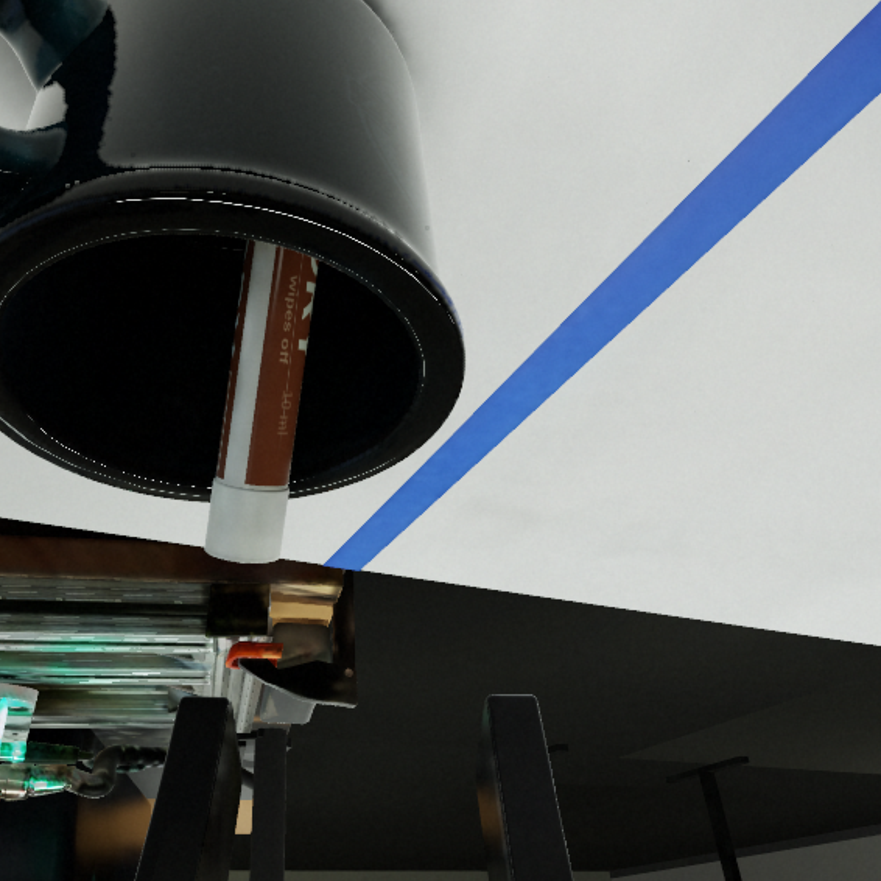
Determine the axial distance between the fingertips and the brown-red marker at pixel <288, 282>.
Around 4 inches to go.

How far left or right of the fingertips is the dark mug at pixel <232, 136>?
From here, 1 inch left.

From the jaws, how far left or right is the spot at <176, 340>?
2 inches left to line up with the spot at <176, 340>.

How much more forward travel do the fingers need to be level with the dark mug at pixel <232, 136>?
About 3 inches along the axis.

Range to the spot at <176, 340>?
Maybe 9 inches.

